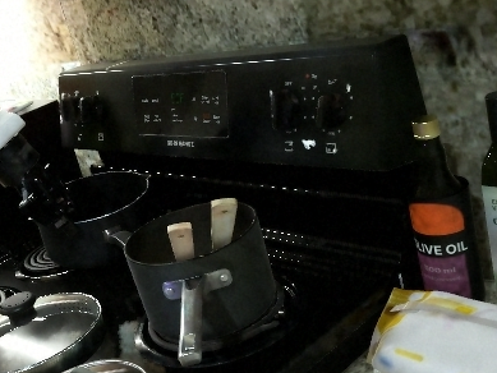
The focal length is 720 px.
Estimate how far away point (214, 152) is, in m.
1.101
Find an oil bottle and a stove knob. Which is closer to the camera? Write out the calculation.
Oil bottle: at (441, 230), depth ≈ 85.1 cm
Stove knob: at (286, 119), depth ≈ 96.1 cm
Comparison: 85.1 < 96.1
Closer to the camera: oil bottle
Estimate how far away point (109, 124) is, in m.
1.313
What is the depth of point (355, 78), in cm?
88.0
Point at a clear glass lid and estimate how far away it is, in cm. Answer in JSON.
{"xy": [67, 319], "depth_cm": 96.8}
